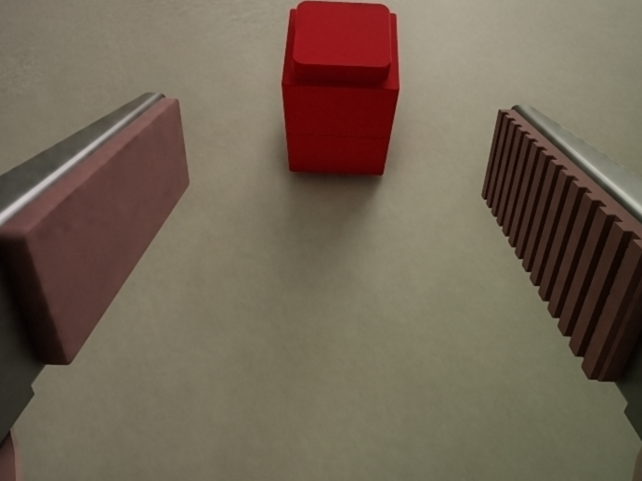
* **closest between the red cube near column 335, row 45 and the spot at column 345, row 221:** the red cube near column 335, row 45
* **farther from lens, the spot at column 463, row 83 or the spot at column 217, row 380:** the spot at column 463, row 83
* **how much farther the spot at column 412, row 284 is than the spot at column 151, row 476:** 0.9 inches
